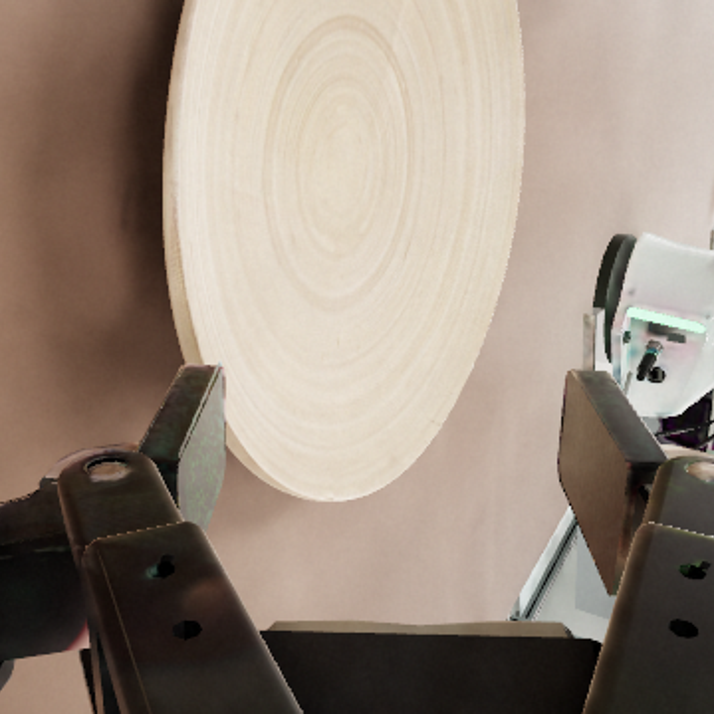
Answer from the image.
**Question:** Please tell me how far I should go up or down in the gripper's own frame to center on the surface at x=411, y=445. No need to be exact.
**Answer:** Offset is 13 cm down.

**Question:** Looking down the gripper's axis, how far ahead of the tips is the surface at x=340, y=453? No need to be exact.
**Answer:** Estimated 21 cm.

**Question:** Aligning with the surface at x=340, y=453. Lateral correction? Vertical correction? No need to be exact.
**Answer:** Move 1 cm left and 11 cm down to align with the surface at x=340, y=453.

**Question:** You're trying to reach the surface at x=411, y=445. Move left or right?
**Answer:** The surface at x=411, y=445? right.

